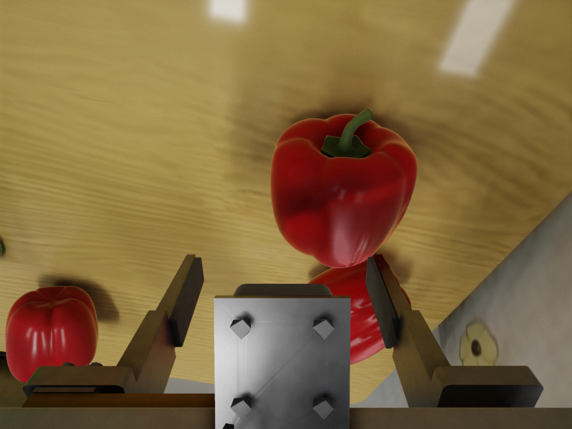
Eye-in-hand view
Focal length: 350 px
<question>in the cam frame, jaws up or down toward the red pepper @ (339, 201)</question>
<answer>up</answer>
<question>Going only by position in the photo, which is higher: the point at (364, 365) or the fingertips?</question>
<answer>the fingertips</answer>
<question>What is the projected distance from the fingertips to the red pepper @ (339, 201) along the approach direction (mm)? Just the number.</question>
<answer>6</answer>
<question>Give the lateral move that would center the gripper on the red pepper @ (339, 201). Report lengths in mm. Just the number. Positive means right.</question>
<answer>+25</answer>
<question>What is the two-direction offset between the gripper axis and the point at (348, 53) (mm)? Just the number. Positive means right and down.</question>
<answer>[+35, -92]</answer>
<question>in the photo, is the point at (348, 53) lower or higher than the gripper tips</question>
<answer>higher</answer>
